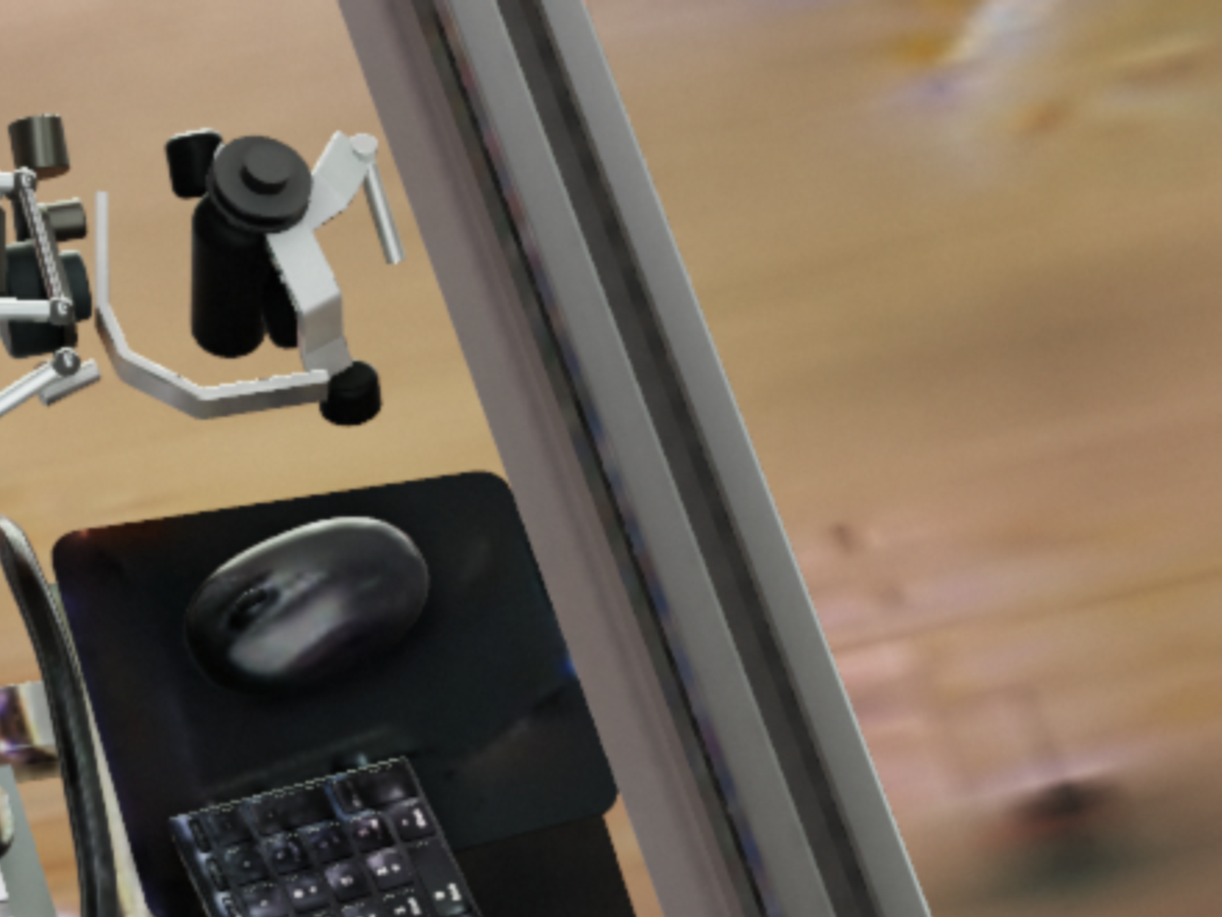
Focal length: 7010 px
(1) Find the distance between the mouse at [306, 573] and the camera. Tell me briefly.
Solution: Somewhere near 2.82m.
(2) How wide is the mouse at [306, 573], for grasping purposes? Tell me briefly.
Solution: roughly 0.06m
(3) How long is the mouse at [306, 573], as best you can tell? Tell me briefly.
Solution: Roughly 0.10m.
